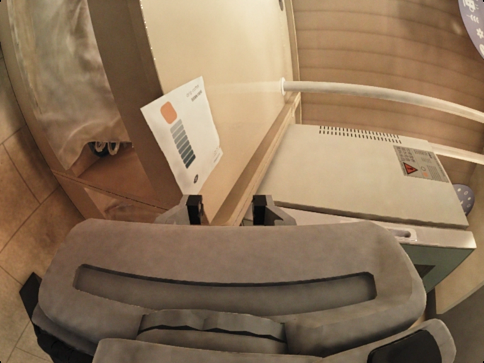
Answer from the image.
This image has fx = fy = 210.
1. Forward distance along the approach axis, fingertips to pixel (166, 123)?
Approx. 4.4 centimeters
2. How far am I from the white packet, measured at the fingertips?
Approx. 8.3 centimeters
3. How much should the hand move up or down, in its own frame, to line up with pixel (166, 123)?
5.3 centimeters up
4. Does the robot need to move its hand up or down, as its camera sees things, to point at pixel (226, 23)?
Up
5. Along the gripper frame's vertical axis, how far is pixel (246, 41) from where the gripper points?
16.1 centimeters up
6. Quick check: fingertips to pixel (246, 41), along the approach axis, how far?
Approx. 25.8 centimeters
